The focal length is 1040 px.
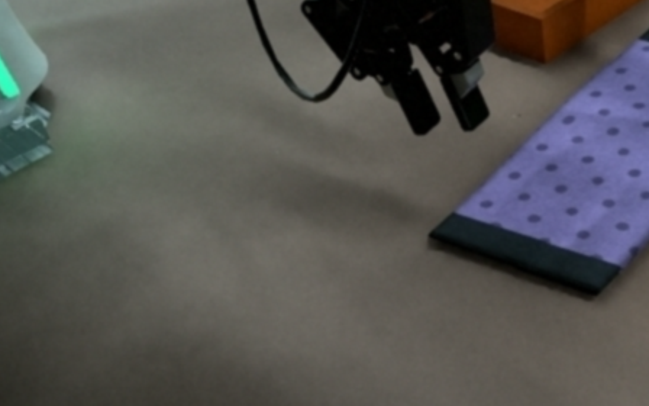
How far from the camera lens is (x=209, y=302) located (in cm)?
66.9

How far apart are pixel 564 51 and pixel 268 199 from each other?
0.27m

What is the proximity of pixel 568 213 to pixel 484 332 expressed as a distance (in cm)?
10.9

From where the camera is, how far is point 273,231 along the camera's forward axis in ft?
2.35

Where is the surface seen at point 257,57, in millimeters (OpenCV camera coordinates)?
(-55, -123, 918)

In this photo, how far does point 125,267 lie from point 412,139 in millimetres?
222

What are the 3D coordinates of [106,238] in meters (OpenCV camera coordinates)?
(-0.149, 0.026, 0.749)

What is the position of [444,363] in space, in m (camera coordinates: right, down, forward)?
(0.067, 0.090, 0.579)

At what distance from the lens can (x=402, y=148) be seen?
764 mm

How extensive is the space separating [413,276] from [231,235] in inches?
5.61

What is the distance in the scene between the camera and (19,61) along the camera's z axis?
2.872 feet

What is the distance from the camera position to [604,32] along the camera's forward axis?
33.04 inches

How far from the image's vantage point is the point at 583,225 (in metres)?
0.64

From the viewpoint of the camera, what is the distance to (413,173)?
29.02 inches

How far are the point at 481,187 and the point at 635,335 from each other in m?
0.17

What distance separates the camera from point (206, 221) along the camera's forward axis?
0.74 m

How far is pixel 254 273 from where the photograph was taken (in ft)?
2.24
